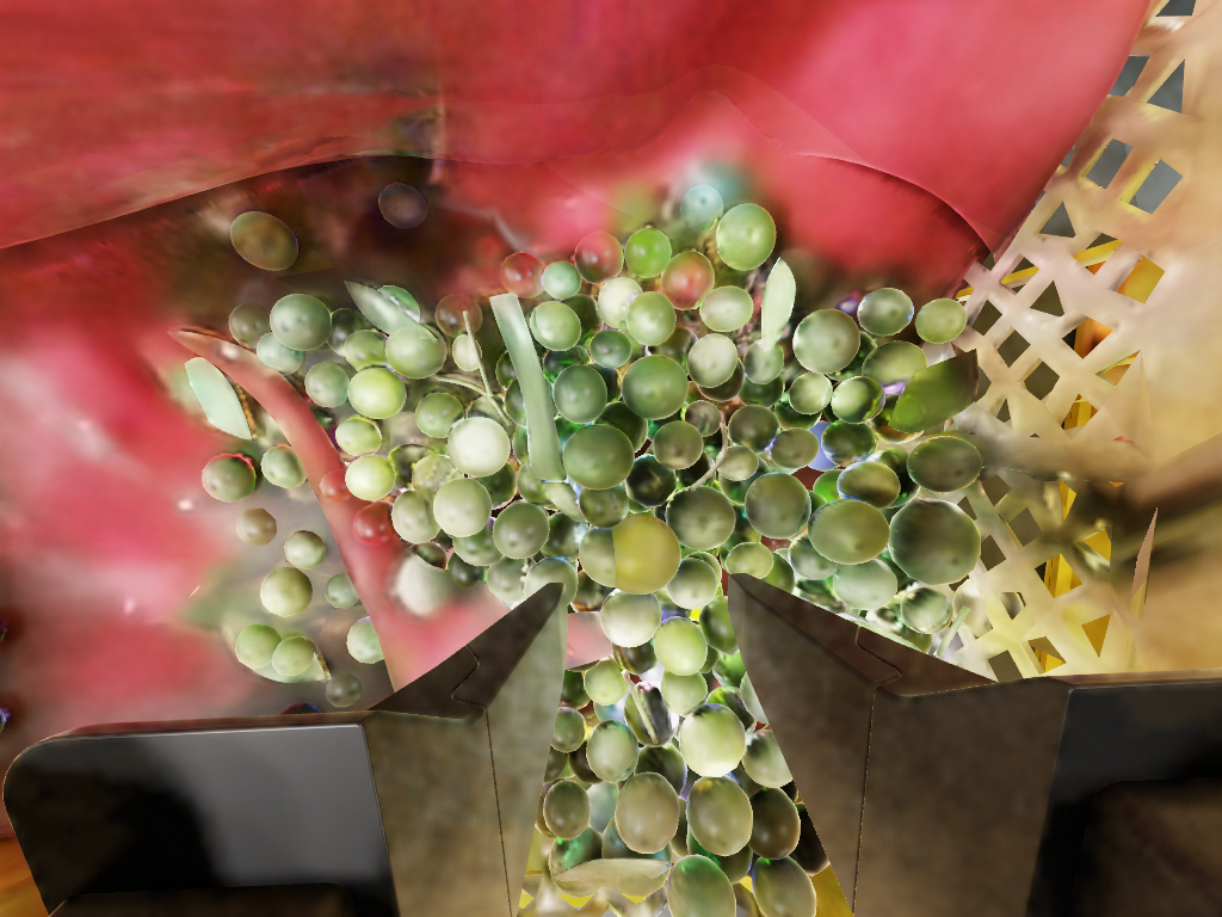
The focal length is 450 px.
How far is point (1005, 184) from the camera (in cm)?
13.0
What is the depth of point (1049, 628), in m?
0.12
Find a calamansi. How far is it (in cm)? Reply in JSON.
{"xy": [627, 627], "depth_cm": 15.1}
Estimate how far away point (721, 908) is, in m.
0.14
